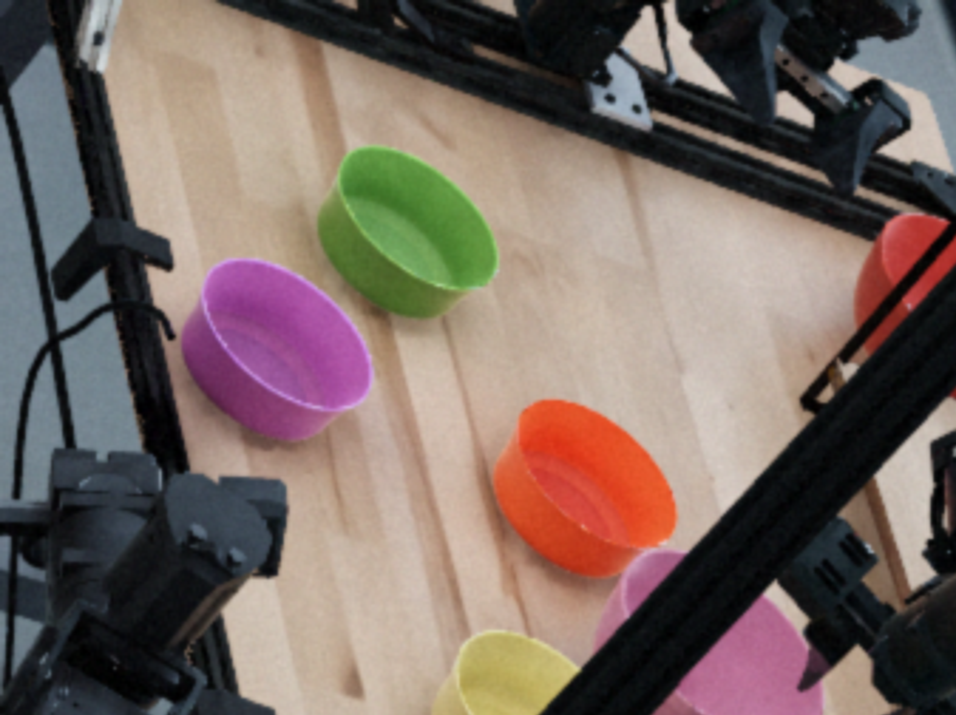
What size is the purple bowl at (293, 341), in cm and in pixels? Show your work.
Actual span ≈ 11.6 cm
Opposite edges: (204, 283), (337, 416)
Span in the image = √((337 - 204)² + (416 - 283)²) = 188 px
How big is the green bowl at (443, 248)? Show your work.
Actual span ≈ 11.6 cm
Opposite edges: (337, 170), (465, 297)
Span in the image = √((465 - 337)² + (297 - 170)²) = 180 px
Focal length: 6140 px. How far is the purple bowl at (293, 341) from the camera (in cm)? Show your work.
Distance = focal length · actual span / span in the image = 6140 · 11.6 / 188 = 378.9 cm
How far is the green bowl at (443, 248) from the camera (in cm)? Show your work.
Distance = focal length · actual span / span in the image = 6140 · 11.6 / 180 = 395.7 cm
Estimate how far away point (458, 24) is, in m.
4.037
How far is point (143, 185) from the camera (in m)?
3.704
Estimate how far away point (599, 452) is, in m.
3.771
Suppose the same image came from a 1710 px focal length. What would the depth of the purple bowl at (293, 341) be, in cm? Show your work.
Distance = focal length · actual span / span in the image = 1710 · 11.6 / 188 = 105.5 cm
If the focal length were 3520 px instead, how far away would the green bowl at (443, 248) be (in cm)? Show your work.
Distance = focal length · actual span / span in the image = 3520 · 11.6 / 180 = 226.8 cm
